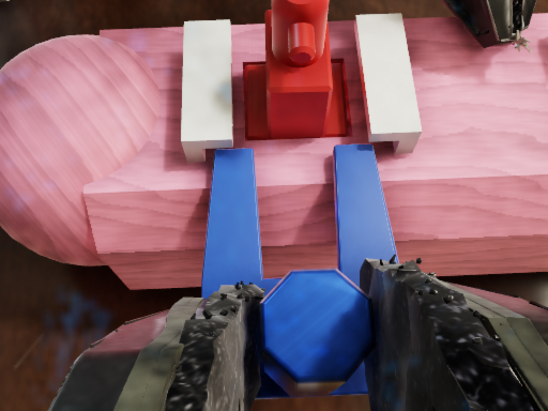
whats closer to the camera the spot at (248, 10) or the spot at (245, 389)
the spot at (245, 389)
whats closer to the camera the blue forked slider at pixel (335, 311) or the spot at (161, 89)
the blue forked slider at pixel (335, 311)
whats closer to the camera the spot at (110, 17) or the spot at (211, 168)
the spot at (211, 168)
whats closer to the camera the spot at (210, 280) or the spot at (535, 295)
the spot at (210, 280)
